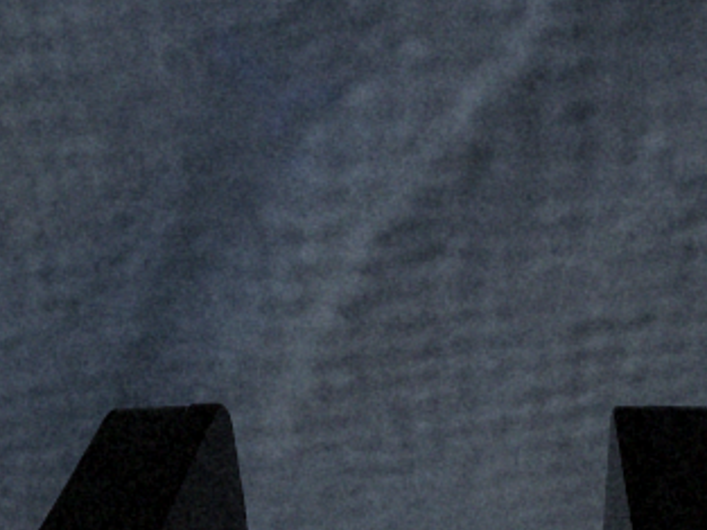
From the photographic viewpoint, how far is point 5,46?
0.133 m

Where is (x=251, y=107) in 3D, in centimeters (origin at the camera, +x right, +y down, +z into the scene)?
(-1.2, -1.8, 12.8)

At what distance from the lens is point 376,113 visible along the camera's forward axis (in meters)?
0.126

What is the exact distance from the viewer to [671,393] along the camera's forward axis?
0.146m

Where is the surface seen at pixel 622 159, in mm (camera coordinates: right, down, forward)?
(34, -13, 129)

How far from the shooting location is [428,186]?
130 millimetres

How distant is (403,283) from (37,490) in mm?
66

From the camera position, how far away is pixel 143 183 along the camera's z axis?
140 mm

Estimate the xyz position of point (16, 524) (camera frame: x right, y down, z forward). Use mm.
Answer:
(-50, 39, 166)

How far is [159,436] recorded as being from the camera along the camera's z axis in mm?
70

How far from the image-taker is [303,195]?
0.130 meters

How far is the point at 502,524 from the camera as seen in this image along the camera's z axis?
0.158m

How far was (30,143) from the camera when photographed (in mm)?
140

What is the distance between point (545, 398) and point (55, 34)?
0.078 meters
